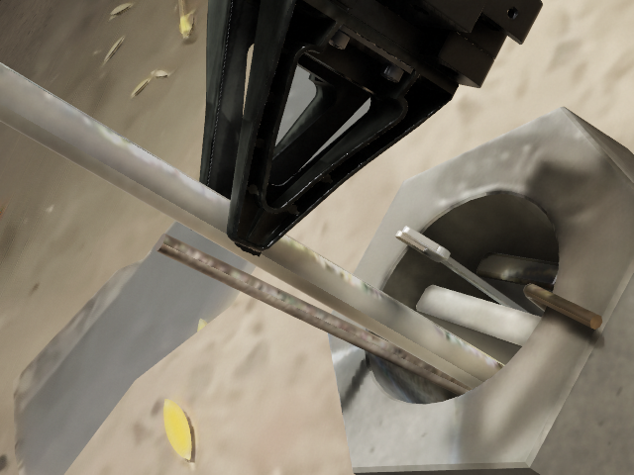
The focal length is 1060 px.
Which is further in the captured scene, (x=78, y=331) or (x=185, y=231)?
(x=78, y=331)

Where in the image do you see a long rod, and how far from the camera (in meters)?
(299, 307), 0.410 meters

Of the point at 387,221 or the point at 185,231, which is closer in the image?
the point at 387,221

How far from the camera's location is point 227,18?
0.320m

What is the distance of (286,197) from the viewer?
1.045 feet

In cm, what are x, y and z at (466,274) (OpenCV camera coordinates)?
(6.2, 1.5, 44.2)

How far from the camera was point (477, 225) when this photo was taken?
17.67 inches

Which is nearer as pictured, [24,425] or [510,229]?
[510,229]

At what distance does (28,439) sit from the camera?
121.9cm

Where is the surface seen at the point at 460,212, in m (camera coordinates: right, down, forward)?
(0.060, -0.011, 0.444)

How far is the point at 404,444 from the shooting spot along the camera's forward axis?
38.6cm

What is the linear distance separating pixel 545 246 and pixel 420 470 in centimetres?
12.5

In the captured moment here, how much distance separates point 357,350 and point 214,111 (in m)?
0.149

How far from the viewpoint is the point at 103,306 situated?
50.18 inches

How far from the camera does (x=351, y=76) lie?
1.035 feet

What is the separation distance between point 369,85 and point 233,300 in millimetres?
686

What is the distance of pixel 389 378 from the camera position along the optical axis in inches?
17.04

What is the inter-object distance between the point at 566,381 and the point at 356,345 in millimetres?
102
